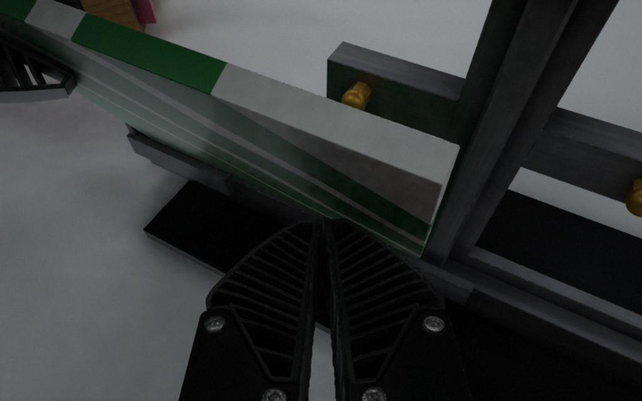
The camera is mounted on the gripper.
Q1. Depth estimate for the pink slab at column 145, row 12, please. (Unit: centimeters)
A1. around 31.5 cm

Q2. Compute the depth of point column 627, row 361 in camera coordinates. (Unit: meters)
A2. around 0.154 m

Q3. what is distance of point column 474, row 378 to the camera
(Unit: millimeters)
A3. around 166 mm

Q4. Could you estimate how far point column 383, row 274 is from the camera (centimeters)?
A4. around 11.7 cm

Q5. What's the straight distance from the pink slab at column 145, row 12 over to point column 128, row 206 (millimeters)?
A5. around 172 mm

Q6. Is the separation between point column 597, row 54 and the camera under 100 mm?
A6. no

